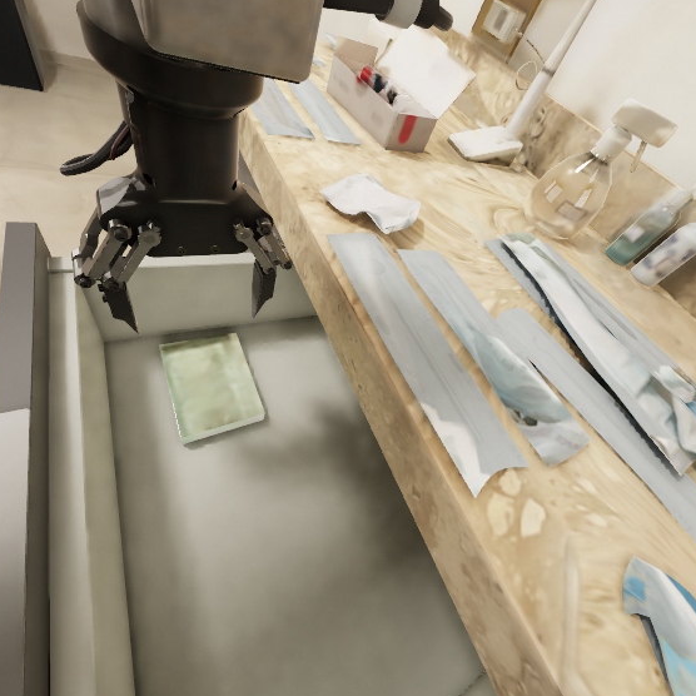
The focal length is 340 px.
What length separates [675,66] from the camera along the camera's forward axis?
17.05 inches

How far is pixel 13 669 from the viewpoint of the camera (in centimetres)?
15.0

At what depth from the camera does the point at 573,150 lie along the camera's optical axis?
0.532 metres

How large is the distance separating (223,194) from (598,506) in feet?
0.969

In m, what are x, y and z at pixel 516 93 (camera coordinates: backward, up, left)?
(-0.599, 0.474, -0.315)

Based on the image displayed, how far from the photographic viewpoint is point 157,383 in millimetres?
368

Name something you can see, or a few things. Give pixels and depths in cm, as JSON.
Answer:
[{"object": "crumpled white packet", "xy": [393, 214], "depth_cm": 32.1}, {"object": "teal dropper bottle", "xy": [671, 210], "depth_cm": 40.3}, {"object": "open carton", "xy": [433, 78], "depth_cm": 45.7}]

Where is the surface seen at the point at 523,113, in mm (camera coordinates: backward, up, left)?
(-523, 381, -287)

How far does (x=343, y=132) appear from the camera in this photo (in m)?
0.430

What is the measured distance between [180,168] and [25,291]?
0.174 m

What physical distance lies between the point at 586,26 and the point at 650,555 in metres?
0.749

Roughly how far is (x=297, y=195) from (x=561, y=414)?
291 mm

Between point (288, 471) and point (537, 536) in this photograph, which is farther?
point (288, 471)

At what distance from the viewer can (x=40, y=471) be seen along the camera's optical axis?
206 mm

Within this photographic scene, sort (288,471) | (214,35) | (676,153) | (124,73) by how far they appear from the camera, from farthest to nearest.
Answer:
(676,153)
(288,471)
(124,73)
(214,35)

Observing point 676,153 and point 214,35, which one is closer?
point 214,35

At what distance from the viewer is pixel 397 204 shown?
13.28 inches

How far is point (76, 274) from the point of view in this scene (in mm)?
203
